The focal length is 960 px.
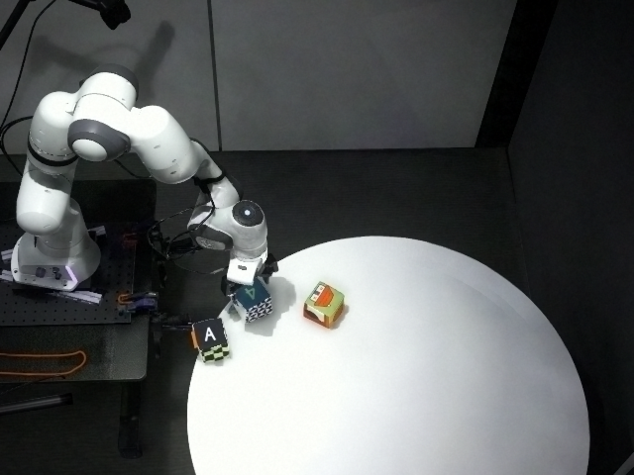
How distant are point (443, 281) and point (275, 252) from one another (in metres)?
1.012

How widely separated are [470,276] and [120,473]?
1288 millimetres

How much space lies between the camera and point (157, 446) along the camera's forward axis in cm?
306.5

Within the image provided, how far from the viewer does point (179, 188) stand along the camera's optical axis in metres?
3.592

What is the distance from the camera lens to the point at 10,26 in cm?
240.5

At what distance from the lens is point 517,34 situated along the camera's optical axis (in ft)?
10.527

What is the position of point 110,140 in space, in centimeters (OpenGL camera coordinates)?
(-40.3, 19.0, -186.5)

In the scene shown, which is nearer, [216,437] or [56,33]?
[216,437]

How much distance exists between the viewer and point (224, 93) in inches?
133.53

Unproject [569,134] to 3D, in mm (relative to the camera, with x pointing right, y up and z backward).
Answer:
(776, 319, -2947)

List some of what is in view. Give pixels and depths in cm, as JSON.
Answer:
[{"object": "block", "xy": [204, 339], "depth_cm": 236.6}]

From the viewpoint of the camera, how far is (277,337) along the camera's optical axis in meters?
2.467

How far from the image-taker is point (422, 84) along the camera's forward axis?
3.401 m

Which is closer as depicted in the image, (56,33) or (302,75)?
(56,33)

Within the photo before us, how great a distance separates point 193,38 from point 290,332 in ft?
3.856

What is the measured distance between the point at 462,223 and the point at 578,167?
0.755 metres

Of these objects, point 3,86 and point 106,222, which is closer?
point 106,222

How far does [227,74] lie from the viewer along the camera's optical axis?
130.23 inches
